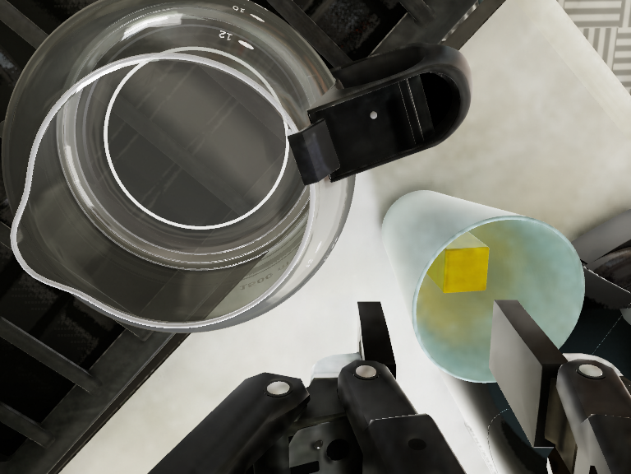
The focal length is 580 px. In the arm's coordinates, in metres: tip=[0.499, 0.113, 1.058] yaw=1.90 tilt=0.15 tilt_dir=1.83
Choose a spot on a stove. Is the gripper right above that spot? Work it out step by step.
Stove: at (40, 443)
Spot straight below the gripper: (259, 91)
Gap right in the image ≈ -0.190 m
Gap up in the image ≈ -0.166 m
Image right, in the arm's axes = (cos(yaw), sin(yaw)) = (cos(1.90), sin(1.90)) = (-0.323, 0.946)
Image up, in the arm's axes = (-sin(yaw), cos(yaw)) = (-0.946, -0.323)
Move = gap right × image right + gap up × image up = -0.190 × (-0.323, 0.946) + (-0.166) × (-0.946, -0.323) = (0.218, -0.126) m
Target = tip + move = (0.499, 0.113) + (0.218, -0.126) = (0.717, -0.013) m
Length of the move = √(0.218² + (-0.126)²) = 0.252 m
Lined up (within 0.02 m)? 0.252 ≥ 0.02, so no
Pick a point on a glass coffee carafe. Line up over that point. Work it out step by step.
Glass coffee carafe: at (196, 186)
Spot straight below the gripper: (259, 91)
Gap right in the image ≈ -0.078 m
Gap up in the image ≈ 0.003 m
Image right, in the arm's axes = (cos(yaw), sin(yaw)) = (cos(1.90), sin(1.90)) = (-0.323, 0.946)
Image up, in the arm's axes = (-sin(yaw), cos(yaw)) = (-0.946, -0.323)
Move = gap right × image right + gap up × image up = -0.078 × (-0.323, 0.946) + 0.003 × (-0.946, -0.323) = (0.022, -0.075) m
Target = tip + move = (0.499, 0.113) + (0.022, -0.075) = (0.521, 0.038) m
Length of the move = √(0.022² + (-0.075)²) = 0.078 m
Already lined up (within 0.02 m)? 0.078 ≥ 0.02, so no
